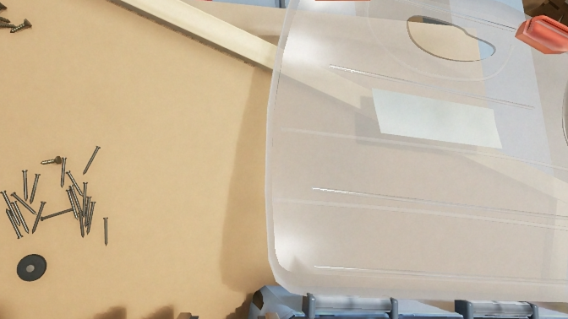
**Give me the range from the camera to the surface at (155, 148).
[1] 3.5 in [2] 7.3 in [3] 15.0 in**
[2] 7.3 in

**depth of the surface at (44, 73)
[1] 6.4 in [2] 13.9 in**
[1] 6.4 in

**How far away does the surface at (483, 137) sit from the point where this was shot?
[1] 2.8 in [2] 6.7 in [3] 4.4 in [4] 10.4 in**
[4] 10.4 in

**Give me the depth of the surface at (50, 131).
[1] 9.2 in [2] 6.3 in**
[2] 6.3 in

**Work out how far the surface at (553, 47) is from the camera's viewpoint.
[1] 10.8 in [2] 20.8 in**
[1] 10.8 in

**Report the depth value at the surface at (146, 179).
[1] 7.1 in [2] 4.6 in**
[1] 7.1 in

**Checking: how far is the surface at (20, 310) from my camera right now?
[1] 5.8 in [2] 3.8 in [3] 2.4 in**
[1] 5.8 in

